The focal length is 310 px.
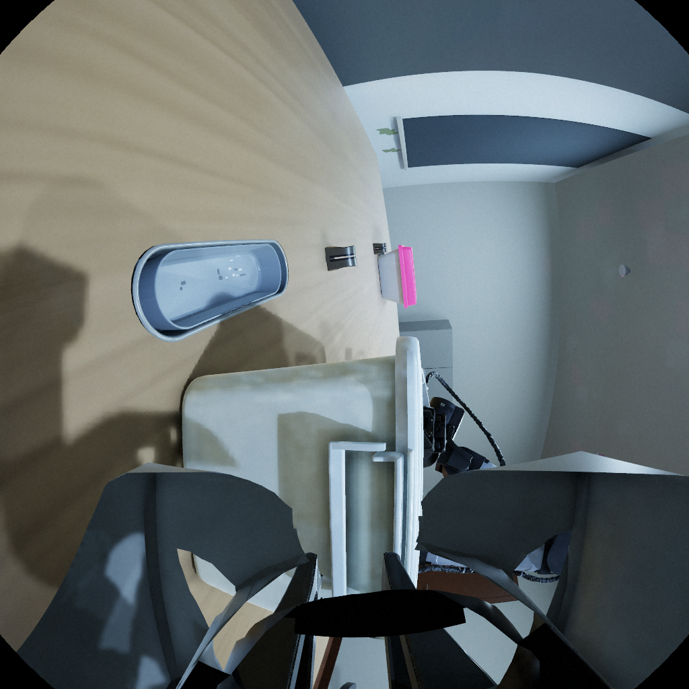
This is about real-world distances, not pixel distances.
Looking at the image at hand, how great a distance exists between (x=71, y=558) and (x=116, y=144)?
0.219 metres

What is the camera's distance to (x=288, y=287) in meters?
0.357

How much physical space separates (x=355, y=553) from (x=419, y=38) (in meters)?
1.145

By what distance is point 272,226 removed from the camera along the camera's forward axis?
12.67 inches

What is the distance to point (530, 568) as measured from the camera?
0.337 meters

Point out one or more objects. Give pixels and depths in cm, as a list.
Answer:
- grey clip (332, 250): 50.1 cm
- grey oval tray (241, 274): 30.7 cm
- white box lid (408, 511): 11.5 cm
- pink lidded storage box (404, 288): 114.6 cm

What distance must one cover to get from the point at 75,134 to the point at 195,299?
16.3 cm

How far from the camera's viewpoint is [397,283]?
1164 millimetres

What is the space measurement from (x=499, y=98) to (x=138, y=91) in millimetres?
1645

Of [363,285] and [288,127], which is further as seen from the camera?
[363,285]

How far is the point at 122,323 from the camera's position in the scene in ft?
0.448

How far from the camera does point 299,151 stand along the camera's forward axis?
408 mm

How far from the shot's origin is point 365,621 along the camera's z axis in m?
0.012

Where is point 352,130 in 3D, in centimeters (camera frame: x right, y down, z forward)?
(2.7, -74.7, 90.8)

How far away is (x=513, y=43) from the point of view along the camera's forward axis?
545 millimetres

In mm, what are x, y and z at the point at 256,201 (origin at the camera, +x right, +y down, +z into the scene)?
(-90, -147, 287)

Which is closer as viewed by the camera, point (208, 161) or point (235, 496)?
point (235, 496)
